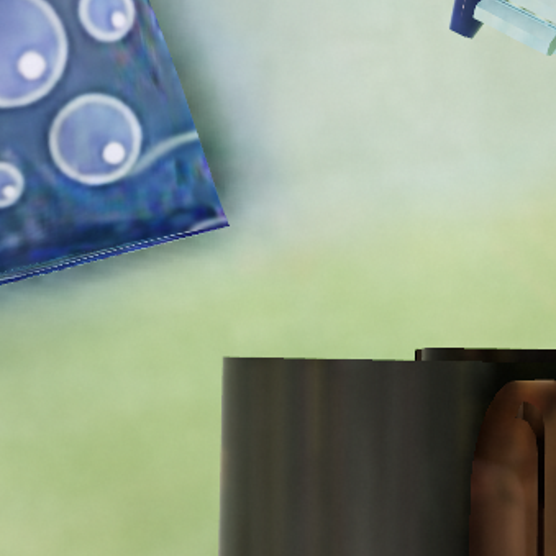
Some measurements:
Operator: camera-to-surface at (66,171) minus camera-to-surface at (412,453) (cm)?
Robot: 15.8
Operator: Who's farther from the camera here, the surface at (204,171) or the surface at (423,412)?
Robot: surface at (204,171)
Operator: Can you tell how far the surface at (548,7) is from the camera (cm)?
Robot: 11.4
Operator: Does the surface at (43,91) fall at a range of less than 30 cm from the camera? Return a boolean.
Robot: true
